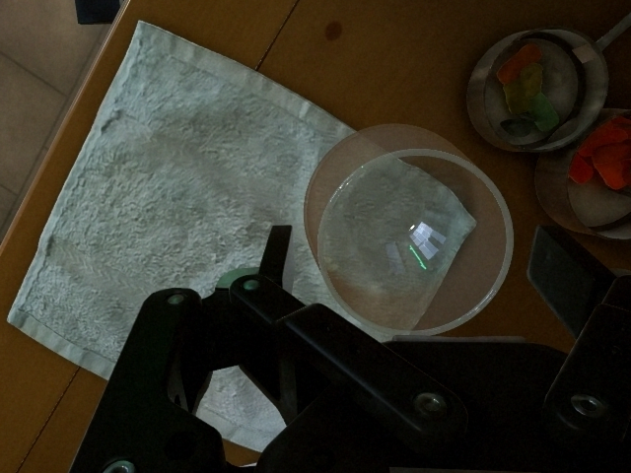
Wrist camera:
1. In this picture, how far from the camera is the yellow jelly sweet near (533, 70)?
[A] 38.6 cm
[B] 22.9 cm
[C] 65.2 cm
B
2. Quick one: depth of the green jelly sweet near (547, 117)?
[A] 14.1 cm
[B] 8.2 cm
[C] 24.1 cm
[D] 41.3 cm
C
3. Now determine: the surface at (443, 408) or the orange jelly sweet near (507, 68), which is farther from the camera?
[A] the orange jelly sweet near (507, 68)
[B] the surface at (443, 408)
A
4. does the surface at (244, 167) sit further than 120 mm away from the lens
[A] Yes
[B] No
A
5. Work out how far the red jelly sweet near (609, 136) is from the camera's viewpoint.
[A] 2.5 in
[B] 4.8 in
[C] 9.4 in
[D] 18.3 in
C
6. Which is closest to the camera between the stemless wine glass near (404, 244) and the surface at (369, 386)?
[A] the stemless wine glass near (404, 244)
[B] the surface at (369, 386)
B
